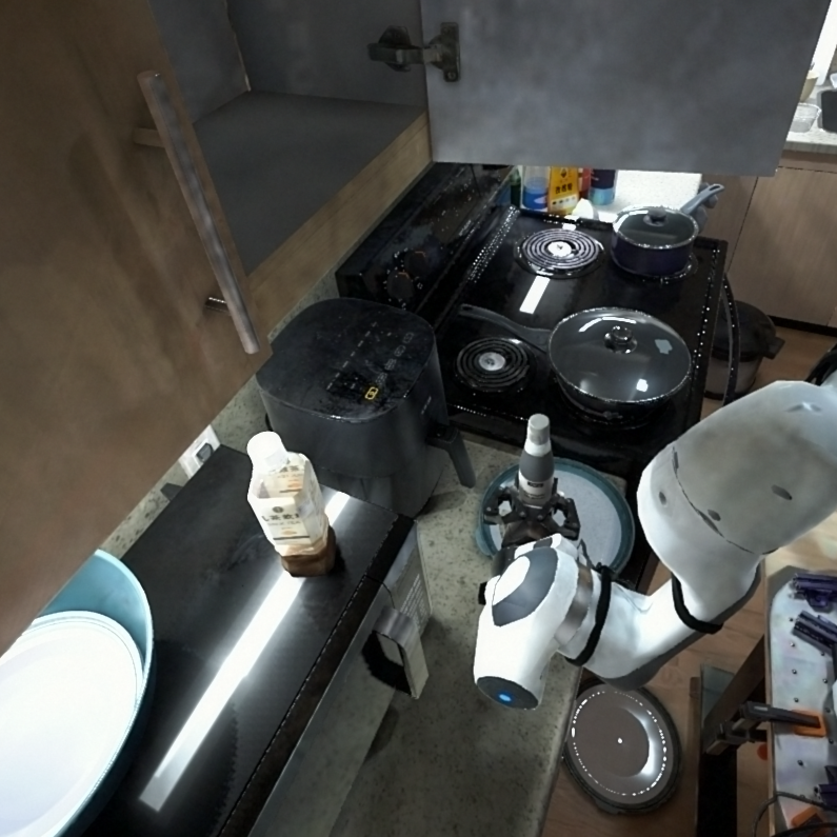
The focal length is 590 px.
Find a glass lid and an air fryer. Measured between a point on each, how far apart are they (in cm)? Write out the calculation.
Glass lid: at (654, 223), depth ≈ 137.8 cm
Air fryer: at (398, 494), depth ≈ 97.8 cm
Difference across the image ≈ 78.1 cm
Depth difference = 137.8 - 97.8 = 40.0 cm
Straight-line distance = √(difference across the image² + depth difference²) = √(78.1² + 40.0²) = 87.7 cm
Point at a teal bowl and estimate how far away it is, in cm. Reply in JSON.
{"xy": [104, 576], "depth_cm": 61.2}
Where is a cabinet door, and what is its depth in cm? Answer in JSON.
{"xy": [773, 275], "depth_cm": 234.3}
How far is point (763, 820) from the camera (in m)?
1.37
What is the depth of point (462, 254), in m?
1.42
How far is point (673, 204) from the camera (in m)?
1.75
